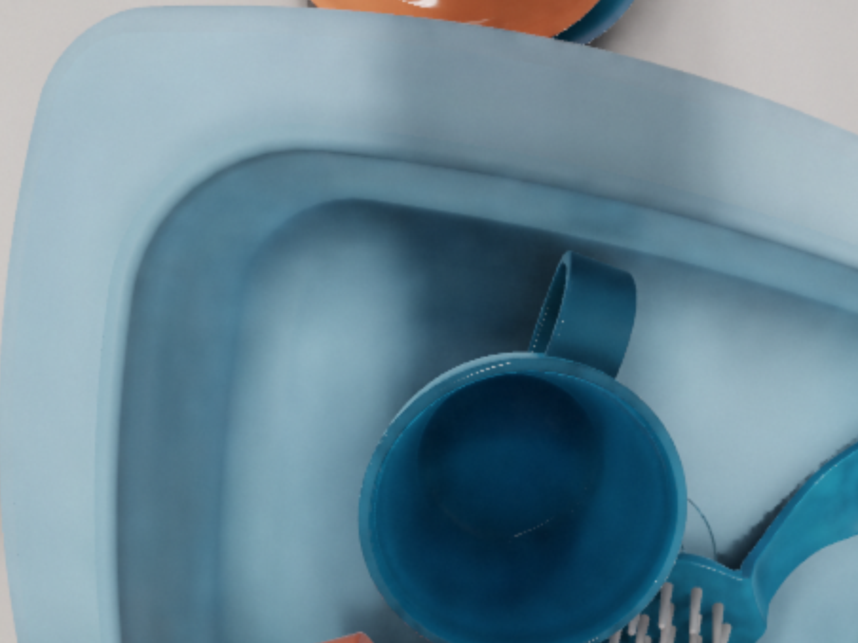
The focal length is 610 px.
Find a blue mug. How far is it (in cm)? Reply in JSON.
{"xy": [557, 497], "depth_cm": 14.2}
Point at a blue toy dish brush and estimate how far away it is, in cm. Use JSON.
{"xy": [712, 596], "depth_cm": 13.0}
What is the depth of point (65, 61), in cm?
7.0
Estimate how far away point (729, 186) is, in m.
0.074
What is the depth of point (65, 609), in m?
0.088
